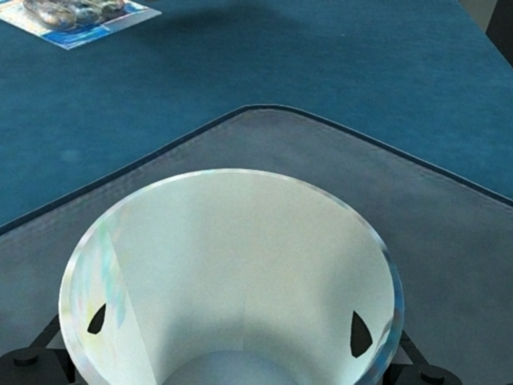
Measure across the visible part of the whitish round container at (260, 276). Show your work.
True span ≈ 8.0 cm
Edges: (63, 276), (399, 276)
Span in pixels = 399 − 63 = 336 px
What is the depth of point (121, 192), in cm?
30.7
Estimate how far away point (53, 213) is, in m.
0.290
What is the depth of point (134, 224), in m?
0.143
